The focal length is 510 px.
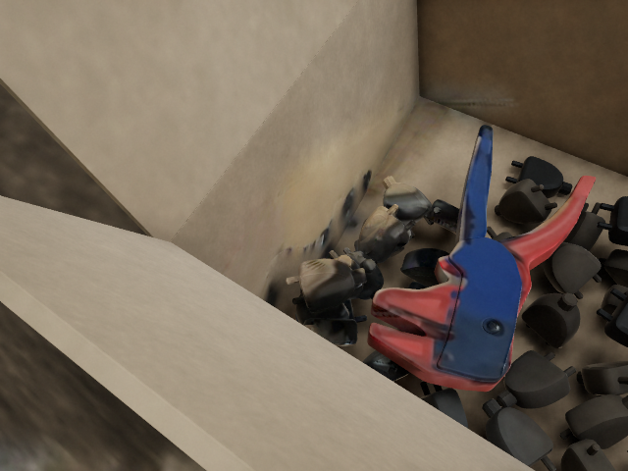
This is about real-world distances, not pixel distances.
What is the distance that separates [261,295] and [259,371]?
194 millimetres

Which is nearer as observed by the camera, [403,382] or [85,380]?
[403,382]

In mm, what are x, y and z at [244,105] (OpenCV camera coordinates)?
(-33, -62, 247)

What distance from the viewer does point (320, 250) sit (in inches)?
14.37

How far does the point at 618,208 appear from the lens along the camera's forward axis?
32.2cm

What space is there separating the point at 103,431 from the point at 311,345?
0.797 feet

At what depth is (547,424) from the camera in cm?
31.2

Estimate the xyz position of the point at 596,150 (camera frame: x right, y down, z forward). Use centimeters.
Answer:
(21.2, -6.4, 38.7)

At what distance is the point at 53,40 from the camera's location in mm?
171

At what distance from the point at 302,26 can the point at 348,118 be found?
8.3 cm

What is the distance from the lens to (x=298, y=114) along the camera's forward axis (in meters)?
0.286

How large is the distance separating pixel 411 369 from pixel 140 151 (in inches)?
6.77

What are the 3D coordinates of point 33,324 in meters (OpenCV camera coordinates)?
(-0.048, 0.015, 0.089)

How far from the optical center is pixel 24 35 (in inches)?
6.45

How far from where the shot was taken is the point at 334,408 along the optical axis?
0.119m

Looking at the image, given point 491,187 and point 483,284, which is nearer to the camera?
point 483,284

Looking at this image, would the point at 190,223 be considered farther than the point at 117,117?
Yes

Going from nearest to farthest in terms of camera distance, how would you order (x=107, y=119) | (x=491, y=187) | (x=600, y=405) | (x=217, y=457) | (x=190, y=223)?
(x=217, y=457)
(x=107, y=119)
(x=190, y=223)
(x=600, y=405)
(x=491, y=187)

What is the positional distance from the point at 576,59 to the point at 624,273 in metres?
0.145

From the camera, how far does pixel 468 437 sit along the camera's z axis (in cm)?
16.2

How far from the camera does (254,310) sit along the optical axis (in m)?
0.178

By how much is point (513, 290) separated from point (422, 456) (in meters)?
0.186

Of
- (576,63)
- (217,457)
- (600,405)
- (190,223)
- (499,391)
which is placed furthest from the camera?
(576,63)
